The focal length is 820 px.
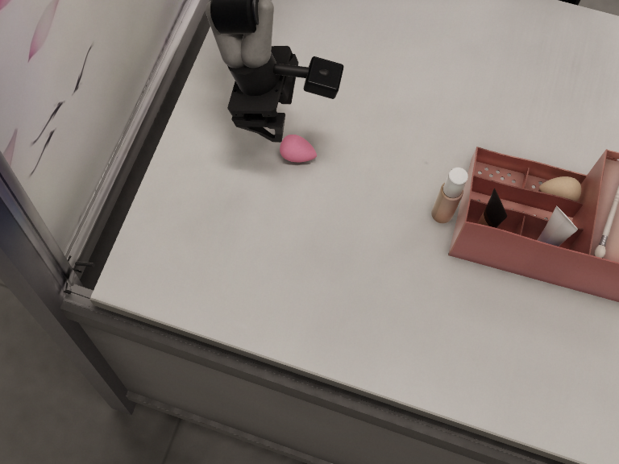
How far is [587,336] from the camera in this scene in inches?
44.24

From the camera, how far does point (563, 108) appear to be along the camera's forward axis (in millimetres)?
1268

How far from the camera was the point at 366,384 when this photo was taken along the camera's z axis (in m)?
1.086

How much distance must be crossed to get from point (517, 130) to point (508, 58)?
0.129 metres

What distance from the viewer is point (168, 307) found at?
111.8 cm

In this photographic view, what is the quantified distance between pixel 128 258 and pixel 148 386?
491 millimetres

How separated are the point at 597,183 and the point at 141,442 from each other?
1.121 m

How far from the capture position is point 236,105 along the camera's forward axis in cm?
104.7

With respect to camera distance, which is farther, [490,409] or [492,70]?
[492,70]

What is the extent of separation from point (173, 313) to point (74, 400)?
802mm

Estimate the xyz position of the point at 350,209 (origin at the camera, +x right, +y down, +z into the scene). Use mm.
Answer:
(58, -32, 1187)

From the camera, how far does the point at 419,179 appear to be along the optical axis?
121.1 centimetres

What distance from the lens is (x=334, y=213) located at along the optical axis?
1184 mm

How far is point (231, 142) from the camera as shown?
1225 millimetres

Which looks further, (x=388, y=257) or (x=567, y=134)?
(x=567, y=134)

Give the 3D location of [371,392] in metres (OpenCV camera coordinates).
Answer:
(0.080, 0.210, 1.081)

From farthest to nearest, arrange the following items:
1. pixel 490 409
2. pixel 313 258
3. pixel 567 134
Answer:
1. pixel 567 134
2. pixel 313 258
3. pixel 490 409
